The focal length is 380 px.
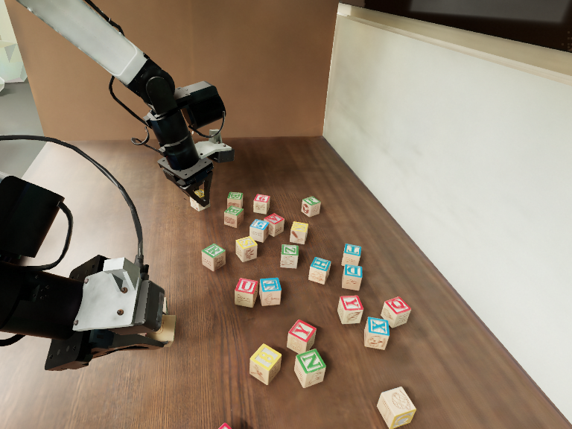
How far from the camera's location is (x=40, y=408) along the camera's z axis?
0.43 meters

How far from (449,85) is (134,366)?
646 millimetres

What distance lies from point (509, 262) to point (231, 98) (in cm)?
86.1

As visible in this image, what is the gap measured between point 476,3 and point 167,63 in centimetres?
76.2

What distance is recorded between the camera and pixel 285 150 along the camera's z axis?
3.687 feet

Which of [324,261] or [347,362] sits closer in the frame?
[347,362]

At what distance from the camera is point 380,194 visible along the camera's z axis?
0.90 metres

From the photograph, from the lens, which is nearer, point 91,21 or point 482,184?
point 91,21

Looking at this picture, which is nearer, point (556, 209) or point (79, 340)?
point (79, 340)

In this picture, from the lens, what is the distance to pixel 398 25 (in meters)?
0.82

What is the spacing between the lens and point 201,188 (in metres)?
0.89

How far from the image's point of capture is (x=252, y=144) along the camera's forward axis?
44.85 inches

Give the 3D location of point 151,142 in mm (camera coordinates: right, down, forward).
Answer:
(-392, -210, 1098)

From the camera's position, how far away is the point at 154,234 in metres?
0.73

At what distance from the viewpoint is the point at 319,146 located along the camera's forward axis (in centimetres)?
116.8

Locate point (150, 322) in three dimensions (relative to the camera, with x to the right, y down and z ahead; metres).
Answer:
(-0.116, 0.093, 0.323)

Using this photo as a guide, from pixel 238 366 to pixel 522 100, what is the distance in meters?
0.52

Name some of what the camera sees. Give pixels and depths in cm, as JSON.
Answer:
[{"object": "wooden block", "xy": [392, 411], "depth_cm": 43.0}]
